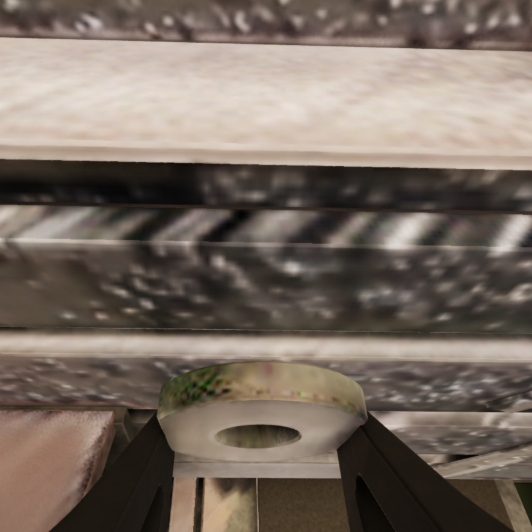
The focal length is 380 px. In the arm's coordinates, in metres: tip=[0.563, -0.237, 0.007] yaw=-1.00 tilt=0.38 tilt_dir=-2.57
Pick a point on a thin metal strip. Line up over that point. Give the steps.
Thin metal strip: pixel (482, 464)
Spot straight below the gripper: (251, 316)
Offset right in the picture ~ 0.139 m
Offset up in the picture ~ -0.144 m
Picture right, in the arm's axes = (cos(yaw), sin(yaw)) = (cos(-1.00), sin(-1.00)) = (0.540, -0.841)
Picture up, in the arm's axes = (-sin(yaw), cos(yaw)) = (0.841, 0.540)
Move = offset right * picture right + offset up * picture up = 0.139 * (0.540, -0.841) + (-0.144) * (0.841, 0.540) = (-0.046, -0.195) m
New position = tip + move = (0.563, -0.237) + (-0.046, -0.195) = (0.517, -0.432) m
Distance to move = sqrt((-0.046)**2 + (-0.195)**2) = 0.200 m
Lined up already (within 0.02 m)? 0.200 >= 0.02, so no
